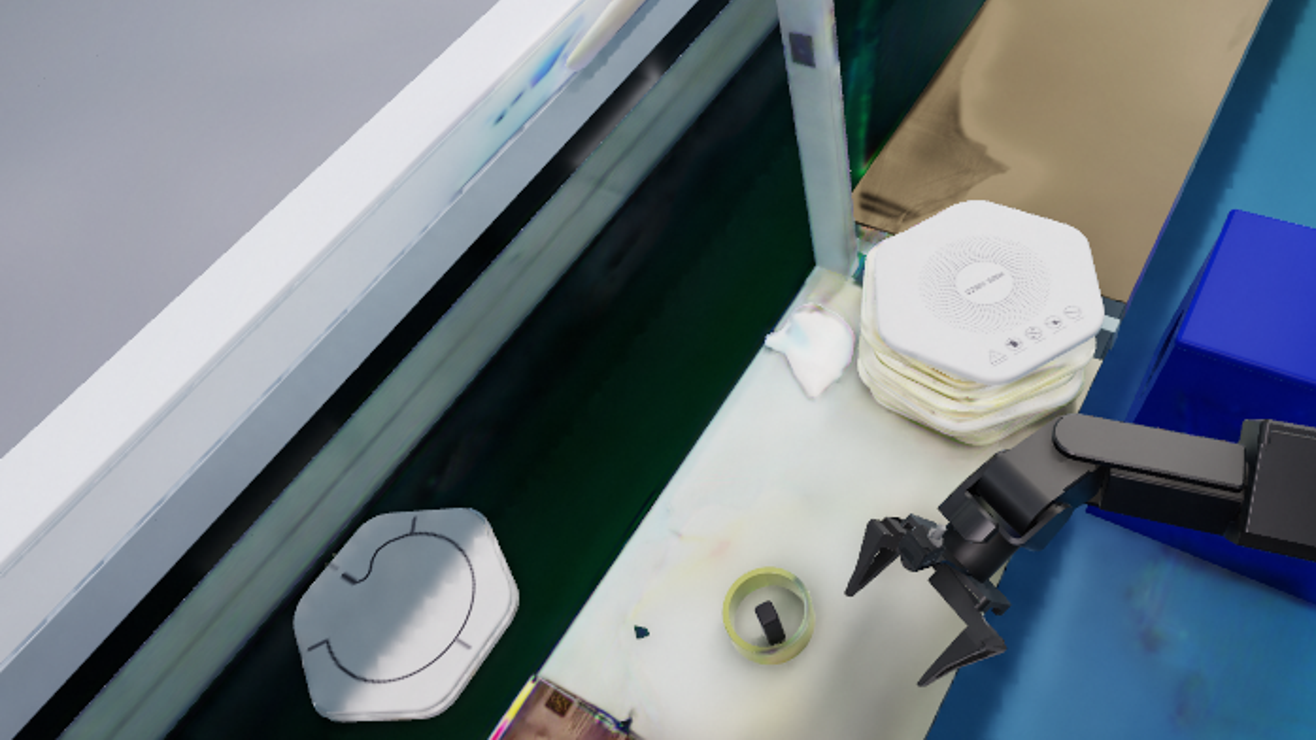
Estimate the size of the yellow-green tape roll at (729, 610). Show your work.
Real size ≈ 9.4 cm
Opposite edges: (747, 572), (790, 658)
Apparent size = √((790 − 747)² + (658 − 572)²) = 96 px
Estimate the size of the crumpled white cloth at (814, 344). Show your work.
Real size ≈ 9.5 cm
Opposite edges: (791, 317), (841, 374)
Apparent size = √((841 − 791)² + (374 − 317)²) = 76 px
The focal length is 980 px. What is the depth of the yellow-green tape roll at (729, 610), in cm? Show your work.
Depth = focal length × real size / apparent size = 980 × 9.4 / 96 = 96.0 cm
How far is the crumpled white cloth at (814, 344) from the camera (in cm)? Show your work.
Depth = focal length × real size / apparent size = 980 × 9.5 / 76 = 122.5 cm
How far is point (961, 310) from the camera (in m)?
1.075
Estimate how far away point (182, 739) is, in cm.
104.9
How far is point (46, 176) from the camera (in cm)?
81.7
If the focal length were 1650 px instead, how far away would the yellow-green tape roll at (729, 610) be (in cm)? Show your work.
Depth = focal length × real size / apparent size = 1650 × 9.4 / 96 = 161.6 cm
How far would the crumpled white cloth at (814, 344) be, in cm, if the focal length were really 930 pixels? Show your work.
Depth = focal length × real size / apparent size = 930 × 9.5 / 76 = 116.2 cm
